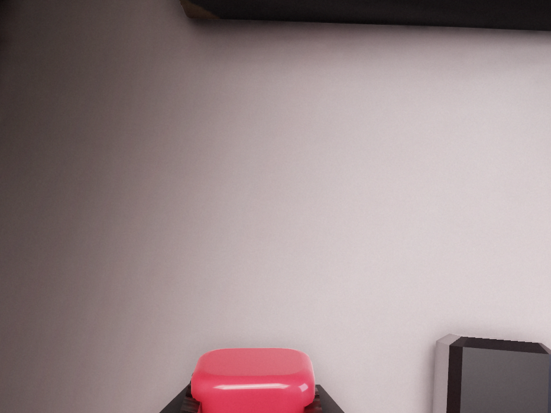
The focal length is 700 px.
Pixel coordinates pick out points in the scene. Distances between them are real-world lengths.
Straight-line distance, the spot at pixel (x=287, y=368) to the spot at pixel (x=450, y=26): nine centimetres.
The spot at pixel (x=207, y=5) lies at roughly sixteen centimetres from the camera.
In this photo, of the spot at pixel (x=222, y=381) and the spot at pixel (x=520, y=396), the more distant one is the spot at pixel (x=520, y=396).
Between the spot at pixel (x=450, y=26) and the spot at pixel (x=204, y=364), the one more in the foreground is the spot at pixel (x=204, y=364).
Out of the spot at pixel (x=455, y=376) and the spot at pixel (x=287, y=368), closest to the camera is the spot at pixel (x=287, y=368).
distance from the spot at pixel (x=222, y=381) to the spot at pixel (x=207, y=5) is roughly nine centimetres
